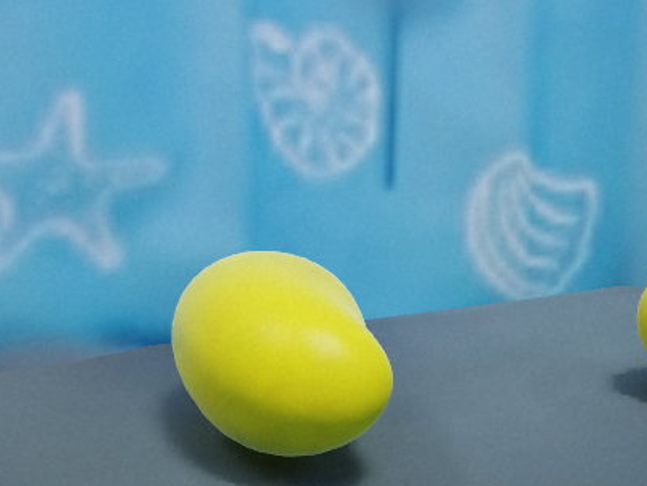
Q: how far is it point <384, 483> to point <569, 378>
a) 21.5 cm
b) 13.5 cm
c) 5.3 cm
d) 8.5 cm
A: b) 13.5 cm
Q: Estimate the camera's range to point <408, 478>.
a) 41.8 cm
b) 28.9 cm
c) 60.3 cm
d) 20.0 cm
A: b) 28.9 cm
Q: In terms of depth, which comes first from the camera: point <384, 483> or point <61, 410>?
a) point <61, 410>
b) point <384, 483>
A: b) point <384, 483>
